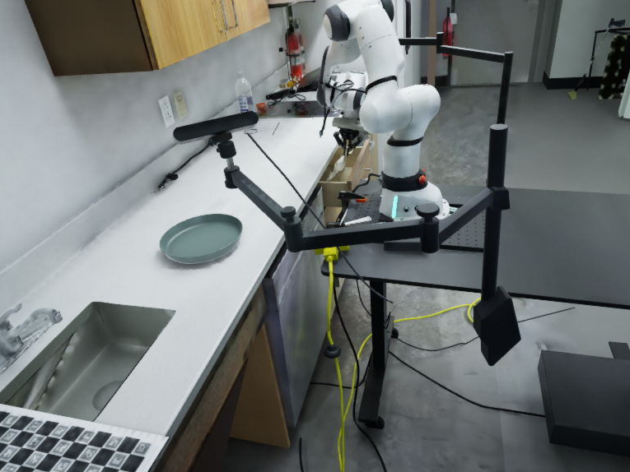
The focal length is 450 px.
lens-to-fire extinguisher at <294, 39> distance ... 2.92m
the grey-green oval dish at <211, 233> or the clear water bottle at <242, 86> farther away ... the clear water bottle
the point at <287, 463> distance to camera ... 1.66m
measured distance the fire extinguisher at <294, 39> to the clear water bottle at <242, 86> ... 1.02m
the point at <565, 198> vs the point at <340, 39> depth delta ... 0.22m
farther item, the point at <183, 224> vs the point at <212, 70> ... the point at <212, 70>
greater camera distance (the point at <211, 73>, the point at <599, 369>) ... the point at <211, 73>
